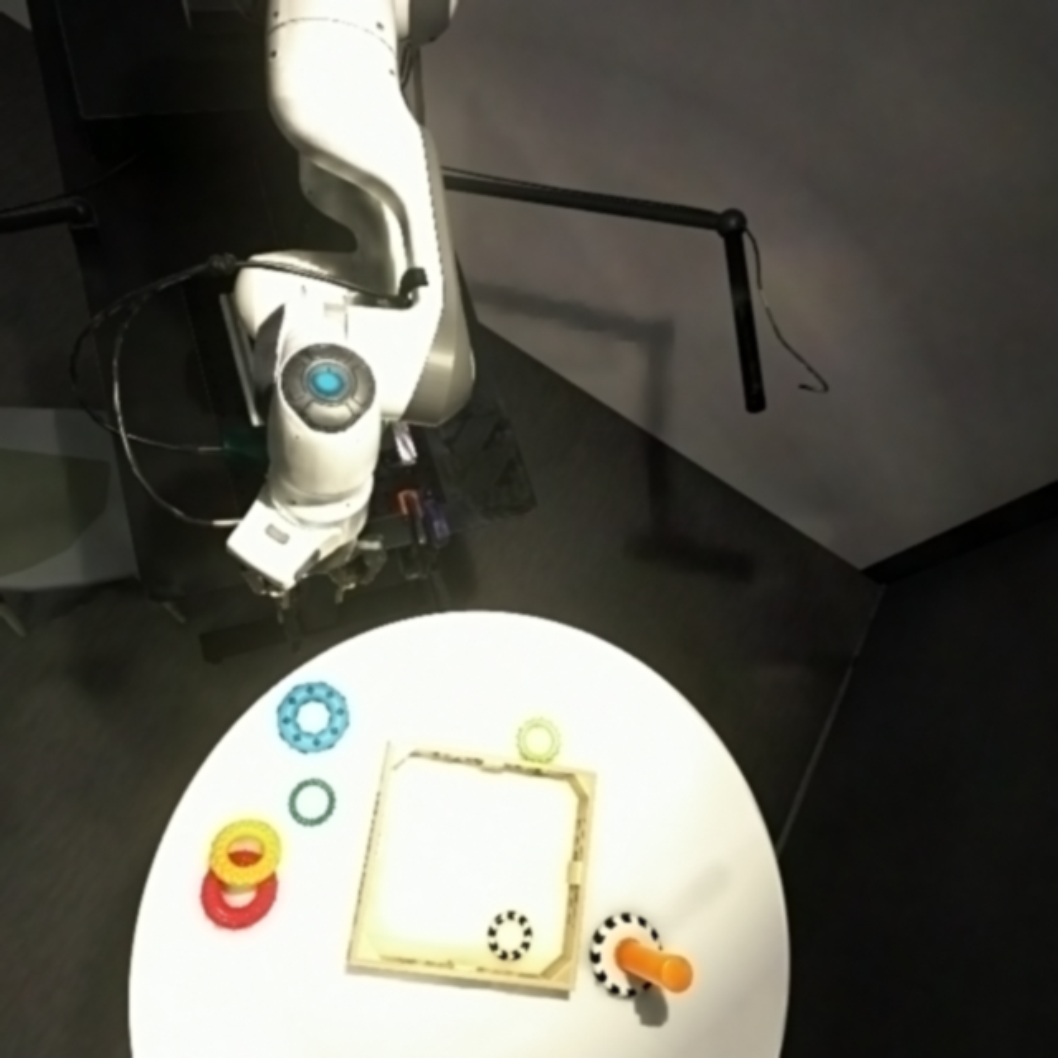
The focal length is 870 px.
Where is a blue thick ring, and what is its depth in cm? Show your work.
Pixel: (301, 741)
Opposite edges: (277, 721), (348, 713)
Apparent size = √((348 − 277)² + (721 − 713)²) = 71 px
True size ≈ 9.4 cm
Depth = focal length × true size / apparent size = 870 × 9.4 / 71 = 115.2 cm
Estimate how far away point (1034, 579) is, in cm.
210.3
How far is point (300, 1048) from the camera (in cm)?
109.0
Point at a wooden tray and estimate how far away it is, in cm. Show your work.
Pixel: (460, 840)
Opposite edges: (367, 851), (586, 877)
Apparent size = √((586 − 367)² + (877 − 851)²) = 221 px
True size ≈ 30.0 cm
Depth = focal length × true size / apparent size = 870 × 30.0 / 221 = 118.1 cm
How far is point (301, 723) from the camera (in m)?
1.212
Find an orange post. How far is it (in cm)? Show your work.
Pixel: (625, 971)
Opposite edges: (608, 991), (659, 940)
Apparent size = √((659 − 608)² + (991 − 940)²) = 72 px
True size ≈ 9.7 cm
Depth = focal length × true size / apparent size = 870 × 9.7 / 72 = 117.2 cm
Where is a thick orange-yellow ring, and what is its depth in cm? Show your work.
Pixel: (233, 834)
Opposite edges: (223, 829), (269, 876)
Apparent size = √((269 − 223)² + (876 − 829)²) = 66 px
True size ≈ 8.6 cm
Depth = focal length × true size / apparent size = 870 × 8.6 / 66 = 113.4 cm
